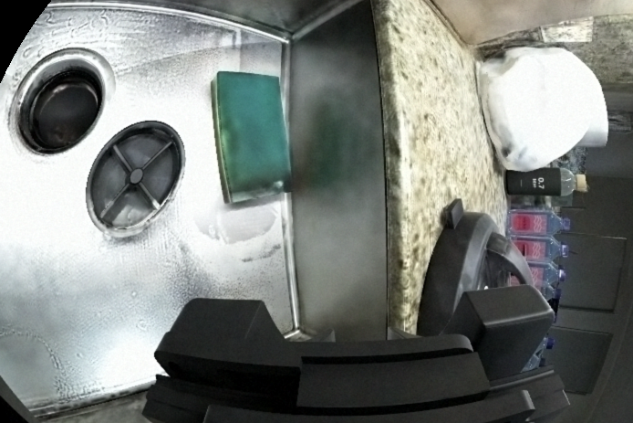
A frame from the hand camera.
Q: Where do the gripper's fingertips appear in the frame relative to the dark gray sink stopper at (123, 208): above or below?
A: In the frame, the gripper's fingertips are below the dark gray sink stopper at (123, 208).
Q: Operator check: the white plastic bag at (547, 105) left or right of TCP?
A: With respect to the fingers, the white plastic bag at (547, 105) is located on the right.
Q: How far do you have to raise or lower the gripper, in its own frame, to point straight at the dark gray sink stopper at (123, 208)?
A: The up/down move of the end effector in its own frame that lines it up with the dark gray sink stopper at (123, 208) is 7.0 cm up.
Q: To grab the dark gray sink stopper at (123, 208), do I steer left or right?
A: Horizontally, the dark gray sink stopper at (123, 208) is offset from the gripper to the left.
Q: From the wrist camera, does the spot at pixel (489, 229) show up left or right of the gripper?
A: To bring the tool in line with the spot at pixel (489, 229), nudge it right.
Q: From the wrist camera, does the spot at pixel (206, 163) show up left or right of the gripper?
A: To center on the spot at pixel (206, 163), the arm must translate left.
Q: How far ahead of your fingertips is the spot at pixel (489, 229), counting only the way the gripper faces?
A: The spot at pixel (489, 229) lies ahead of the gripper tips, along the gripper axis, by 11.9 cm.
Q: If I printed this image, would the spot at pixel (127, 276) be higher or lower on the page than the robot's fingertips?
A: The spot at pixel (127, 276) is higher in the image.
